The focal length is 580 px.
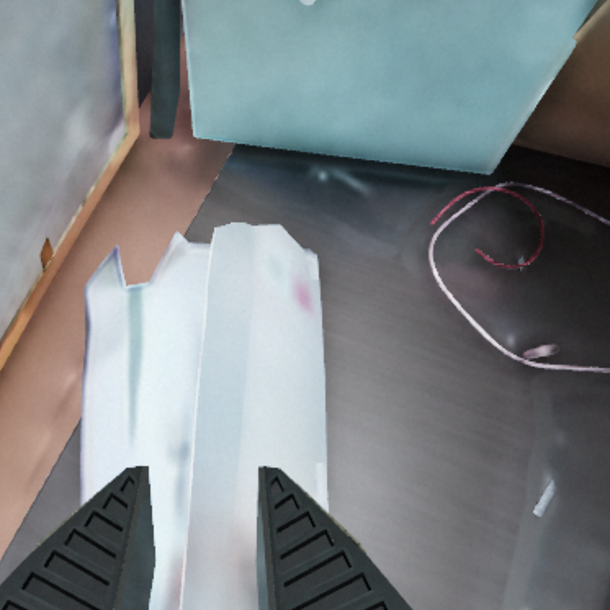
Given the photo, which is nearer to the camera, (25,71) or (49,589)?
(49,589)

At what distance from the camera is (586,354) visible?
0.246 m

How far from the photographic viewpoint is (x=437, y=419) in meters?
0.225

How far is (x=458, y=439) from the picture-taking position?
22.2cm

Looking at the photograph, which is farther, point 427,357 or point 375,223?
point 375,223

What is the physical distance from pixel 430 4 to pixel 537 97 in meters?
0.064

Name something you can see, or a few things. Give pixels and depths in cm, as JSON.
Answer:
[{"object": "dark strip", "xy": [159, 112], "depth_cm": 27.2}]

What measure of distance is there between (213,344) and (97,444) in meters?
0.072

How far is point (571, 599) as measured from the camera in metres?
0.204

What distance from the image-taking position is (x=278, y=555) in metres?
0.099

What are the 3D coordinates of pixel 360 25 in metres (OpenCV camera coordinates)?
(0.020, -0.102, 0.207)

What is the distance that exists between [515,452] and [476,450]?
14 millimetres

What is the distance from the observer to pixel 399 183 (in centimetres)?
27.4

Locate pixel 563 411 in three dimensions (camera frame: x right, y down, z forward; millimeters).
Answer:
(95, 39, 233)

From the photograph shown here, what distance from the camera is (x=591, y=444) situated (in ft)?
0.752

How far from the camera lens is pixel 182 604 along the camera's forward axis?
0.121 meters

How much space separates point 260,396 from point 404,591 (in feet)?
0.254
